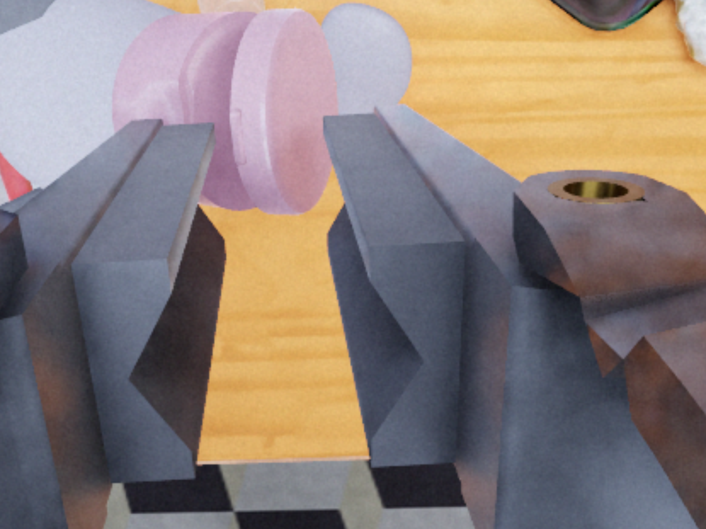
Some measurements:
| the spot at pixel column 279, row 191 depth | 11 centimeters. |
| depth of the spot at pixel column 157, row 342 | 7 centimeters. |
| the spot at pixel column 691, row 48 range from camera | 39 centimeters. |
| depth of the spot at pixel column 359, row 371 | 8 centimeters. |
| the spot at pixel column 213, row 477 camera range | 105 centimeters. |
